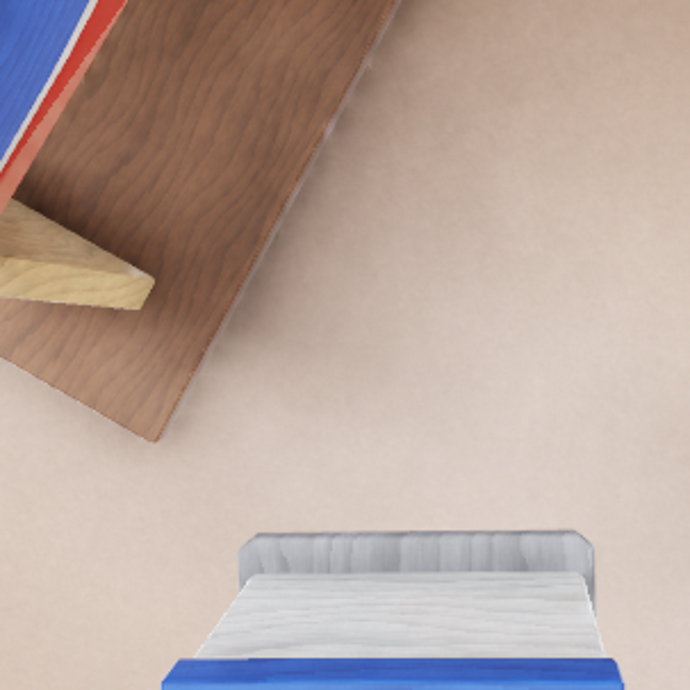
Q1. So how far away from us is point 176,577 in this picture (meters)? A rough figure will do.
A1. 0.40 m

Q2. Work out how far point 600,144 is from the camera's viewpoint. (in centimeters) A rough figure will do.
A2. 37 cm

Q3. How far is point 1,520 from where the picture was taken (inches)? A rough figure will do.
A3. 16 in

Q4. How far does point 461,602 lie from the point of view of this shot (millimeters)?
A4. 168 mm

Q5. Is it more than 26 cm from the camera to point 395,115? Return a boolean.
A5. true

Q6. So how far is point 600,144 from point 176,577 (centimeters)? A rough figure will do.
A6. 21 cm

